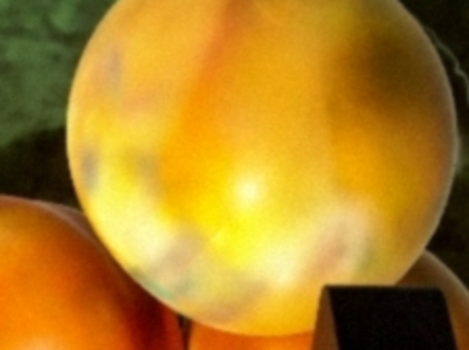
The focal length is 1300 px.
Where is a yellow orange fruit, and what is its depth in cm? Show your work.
Pixel: (247, 144)
Edges: (127, 270), (397, 0)
Span in pixels = sqrt((397 - 127)**2 + (270 - 0)**2) = 382 px
True span ~ 5.9 cm
Depth = focal length * true span / span in pixels = 1300 * 5.9 / 382 = 20.1 cm
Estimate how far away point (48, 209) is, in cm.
24.3
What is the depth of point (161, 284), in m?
0.207
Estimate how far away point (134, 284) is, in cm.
24.1
